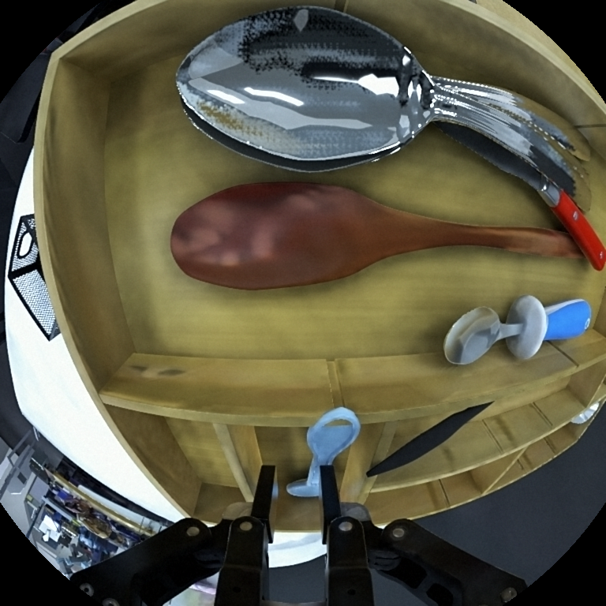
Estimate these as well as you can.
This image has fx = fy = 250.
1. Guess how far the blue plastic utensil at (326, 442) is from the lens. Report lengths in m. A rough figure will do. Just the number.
0.09
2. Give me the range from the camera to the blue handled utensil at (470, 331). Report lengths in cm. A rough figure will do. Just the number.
9
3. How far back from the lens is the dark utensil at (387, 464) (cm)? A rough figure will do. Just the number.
9
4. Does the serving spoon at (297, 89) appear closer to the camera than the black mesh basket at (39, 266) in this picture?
Yes.
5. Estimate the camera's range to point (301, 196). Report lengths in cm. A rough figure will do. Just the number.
8
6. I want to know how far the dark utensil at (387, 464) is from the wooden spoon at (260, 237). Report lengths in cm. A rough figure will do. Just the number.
11
